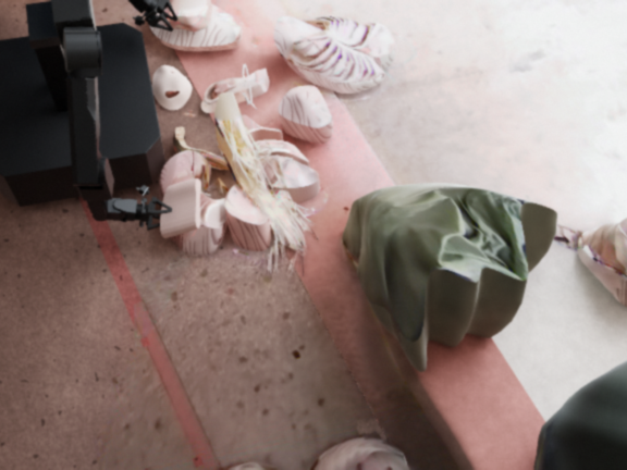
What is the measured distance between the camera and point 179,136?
296.7 centimetres

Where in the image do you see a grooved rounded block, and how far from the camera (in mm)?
(315, 127), 2957 mm

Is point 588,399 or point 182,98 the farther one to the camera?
point 182,98

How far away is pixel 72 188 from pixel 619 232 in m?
1.894

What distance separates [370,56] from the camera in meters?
3.210

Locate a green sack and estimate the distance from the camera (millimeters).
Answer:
(478, 236), 2460 millimeters

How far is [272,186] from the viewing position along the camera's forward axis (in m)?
2.814

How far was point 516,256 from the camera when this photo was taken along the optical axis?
7.921ft

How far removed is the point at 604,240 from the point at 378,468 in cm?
111.2

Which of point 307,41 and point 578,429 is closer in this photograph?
point 578,429

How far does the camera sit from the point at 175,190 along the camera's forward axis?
2762mm

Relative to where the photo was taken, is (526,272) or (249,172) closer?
(526,272)

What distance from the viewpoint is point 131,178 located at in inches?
112.01

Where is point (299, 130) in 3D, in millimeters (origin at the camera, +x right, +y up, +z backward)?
(-52, 398, -3000)

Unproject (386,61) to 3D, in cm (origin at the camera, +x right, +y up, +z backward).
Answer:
(29.9, 70.9, -324.7)

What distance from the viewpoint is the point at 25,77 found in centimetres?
284.0

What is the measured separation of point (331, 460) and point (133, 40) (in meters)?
1.680

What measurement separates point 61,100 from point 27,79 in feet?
0.706

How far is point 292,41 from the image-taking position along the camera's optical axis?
3083mm

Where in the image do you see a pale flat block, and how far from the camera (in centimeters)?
[188,211], 271.8 centimeters
